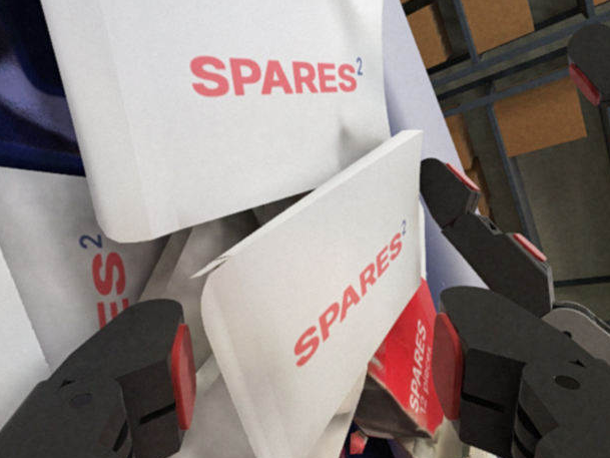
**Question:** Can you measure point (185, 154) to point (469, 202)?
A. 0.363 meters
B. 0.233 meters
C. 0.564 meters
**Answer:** B

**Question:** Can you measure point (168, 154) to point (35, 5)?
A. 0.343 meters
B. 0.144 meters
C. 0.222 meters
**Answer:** B

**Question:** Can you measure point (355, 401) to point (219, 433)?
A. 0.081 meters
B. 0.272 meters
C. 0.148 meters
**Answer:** C

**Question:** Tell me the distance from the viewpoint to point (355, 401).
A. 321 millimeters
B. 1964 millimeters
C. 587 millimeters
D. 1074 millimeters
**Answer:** A

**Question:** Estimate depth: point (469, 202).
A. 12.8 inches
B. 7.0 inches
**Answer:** A

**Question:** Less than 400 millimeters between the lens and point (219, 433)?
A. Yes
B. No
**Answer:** A

